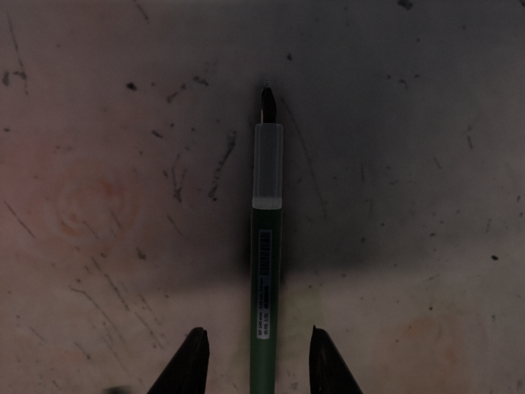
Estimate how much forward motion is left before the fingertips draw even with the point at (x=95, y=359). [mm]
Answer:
~17 mm
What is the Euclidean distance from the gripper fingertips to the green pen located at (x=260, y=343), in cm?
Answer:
~2.4 cm
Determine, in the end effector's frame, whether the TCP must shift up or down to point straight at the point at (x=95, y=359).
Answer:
down
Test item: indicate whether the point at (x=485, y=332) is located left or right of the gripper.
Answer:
right
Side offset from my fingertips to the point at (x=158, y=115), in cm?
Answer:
4.2 cm to the left
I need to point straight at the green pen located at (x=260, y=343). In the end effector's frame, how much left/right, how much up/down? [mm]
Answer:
1 mm to the left, 19 mm down
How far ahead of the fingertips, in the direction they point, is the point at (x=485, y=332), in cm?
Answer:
~2.7 cm
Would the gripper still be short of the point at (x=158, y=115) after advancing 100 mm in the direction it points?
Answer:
no
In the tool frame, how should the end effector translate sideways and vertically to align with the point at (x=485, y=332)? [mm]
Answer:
93 mm to the right, 25 mm down
